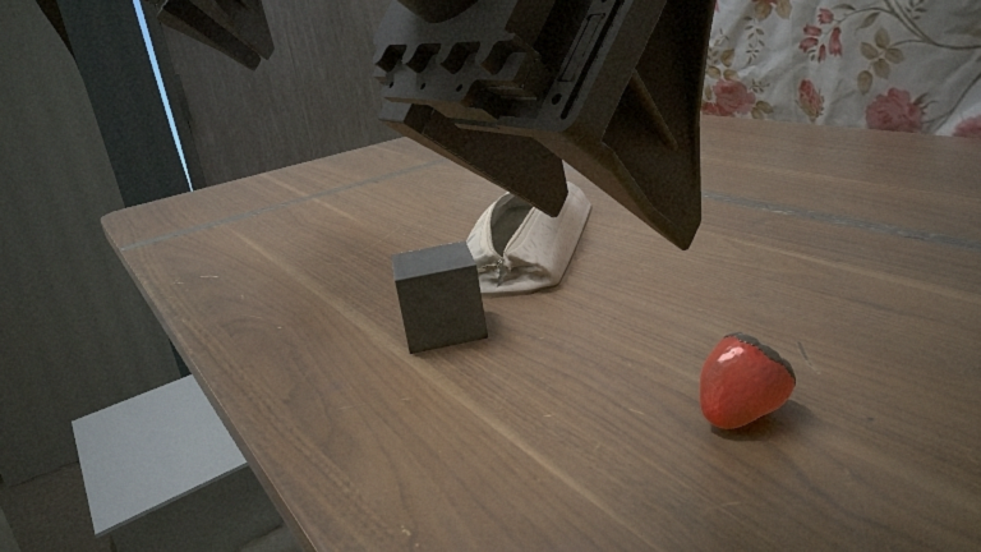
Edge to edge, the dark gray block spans 52 millimeters.
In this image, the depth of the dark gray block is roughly 494 millimeters.
